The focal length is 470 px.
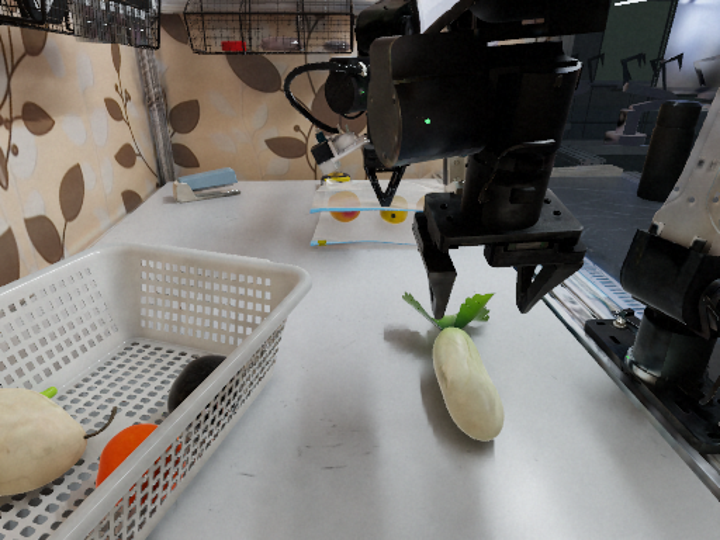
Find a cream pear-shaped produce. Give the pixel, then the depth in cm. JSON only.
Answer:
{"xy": [31, 438], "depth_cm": 33.0}

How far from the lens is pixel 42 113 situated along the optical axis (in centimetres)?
74.3

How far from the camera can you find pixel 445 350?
1.497 feet

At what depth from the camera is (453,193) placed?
370 mm

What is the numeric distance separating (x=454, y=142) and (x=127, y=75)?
1.050m

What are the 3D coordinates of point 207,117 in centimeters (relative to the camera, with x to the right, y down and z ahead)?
(-39.7, -39.7, 121.6)

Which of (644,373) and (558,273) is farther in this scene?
(644,373)

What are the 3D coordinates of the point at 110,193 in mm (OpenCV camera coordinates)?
(-515, -158, 965)

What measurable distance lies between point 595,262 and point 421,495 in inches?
21.49

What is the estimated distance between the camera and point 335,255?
0.775m

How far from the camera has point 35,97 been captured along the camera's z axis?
72.6 cm

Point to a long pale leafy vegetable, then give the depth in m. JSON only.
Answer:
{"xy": [450, 367], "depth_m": 0.435}

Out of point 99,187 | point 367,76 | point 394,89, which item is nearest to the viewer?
point 394,89

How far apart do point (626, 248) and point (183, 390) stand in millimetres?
748

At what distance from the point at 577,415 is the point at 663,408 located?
7.6cm

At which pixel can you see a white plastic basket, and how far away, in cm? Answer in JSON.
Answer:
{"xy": [111, 277], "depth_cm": 51.7}

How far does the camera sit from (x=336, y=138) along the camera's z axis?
72.1 cm

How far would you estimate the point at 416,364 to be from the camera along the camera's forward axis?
1.647 feet

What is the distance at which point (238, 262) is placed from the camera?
1.587 ft

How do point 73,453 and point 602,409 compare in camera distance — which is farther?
point 602,409
